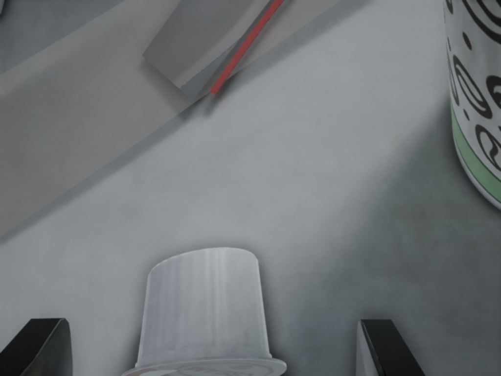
In the end effector frame, the vertical misalignment between the approach axis and the spot at pixel (357, 47) is 62 mm up.
The approach-axis offset between the TCP and the spot at pixel (326, 153) is 46 mm.
In gripper coordinates, the offset from the fingertips to the spot at pixel (71, 246) is 44 mm left, 7 mm up and 51 mm forward.
